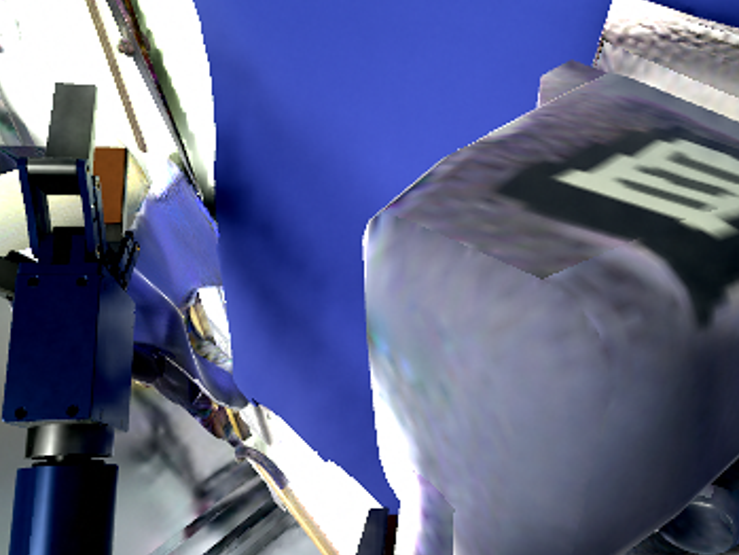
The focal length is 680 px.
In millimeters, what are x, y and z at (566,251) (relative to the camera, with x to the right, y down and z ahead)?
(23, -3, 80)

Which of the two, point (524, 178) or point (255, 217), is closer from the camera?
point (524, 178)

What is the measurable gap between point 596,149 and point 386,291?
44 millimetres

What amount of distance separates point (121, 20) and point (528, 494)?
479 mm

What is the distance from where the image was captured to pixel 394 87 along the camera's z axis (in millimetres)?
295

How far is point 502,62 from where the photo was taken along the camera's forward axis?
0.242 meters

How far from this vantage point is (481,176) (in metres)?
0.098

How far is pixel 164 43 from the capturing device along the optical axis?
1.568 ft

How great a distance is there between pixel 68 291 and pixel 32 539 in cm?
12.2

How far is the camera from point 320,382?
512mm

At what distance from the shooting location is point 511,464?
8.5cm

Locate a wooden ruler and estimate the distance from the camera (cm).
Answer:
[291, 500], 83.3 cm

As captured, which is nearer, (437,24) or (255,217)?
(437,24)

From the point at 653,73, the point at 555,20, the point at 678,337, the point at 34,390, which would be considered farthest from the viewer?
the point at 34,390

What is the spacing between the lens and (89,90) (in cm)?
40.1

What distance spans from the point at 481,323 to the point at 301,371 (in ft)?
1.508

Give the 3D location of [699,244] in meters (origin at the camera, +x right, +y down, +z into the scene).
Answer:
(0.039, -0.004, 0.078)

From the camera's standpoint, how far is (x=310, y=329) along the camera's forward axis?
1.553 ft
